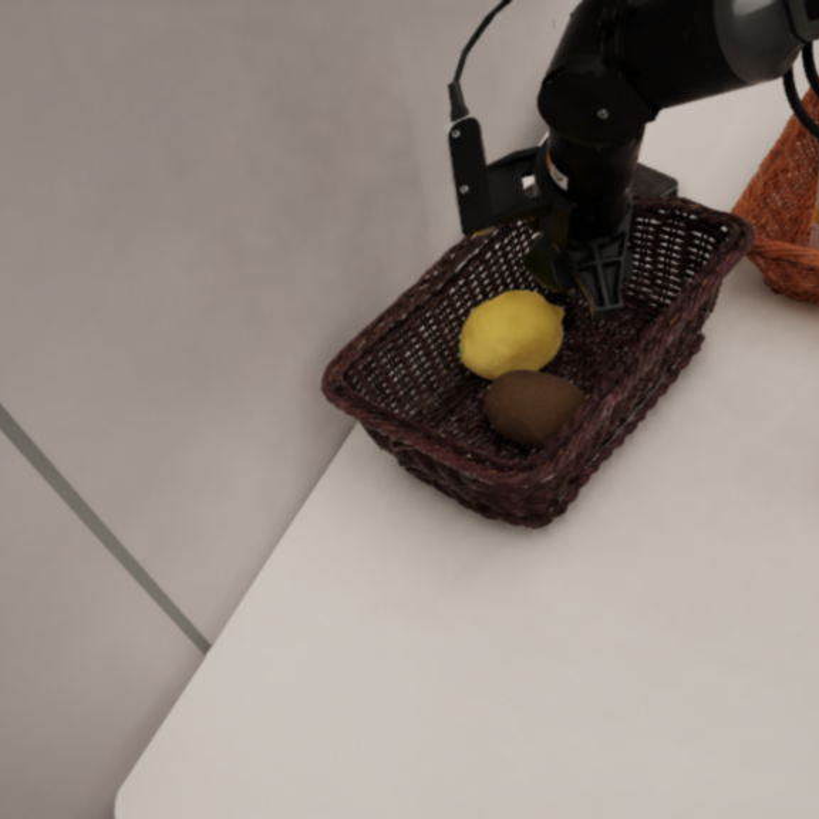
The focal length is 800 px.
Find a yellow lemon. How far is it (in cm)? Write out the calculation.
Location: (523, 326)
Edges: (460, 334), (562, 334)
Size in the image = 562 − 460 = 102 px
Physical size ≈ 8.1 cm
Depth = focal length × physical size ÷ size in the image = 800 × 8.1 ÷ 102 = 63.5 cm
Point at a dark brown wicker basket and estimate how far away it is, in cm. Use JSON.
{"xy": [649, 359], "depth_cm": 51.4}
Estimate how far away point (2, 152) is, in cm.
34.7
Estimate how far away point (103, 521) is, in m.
0.44
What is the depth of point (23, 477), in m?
0.39
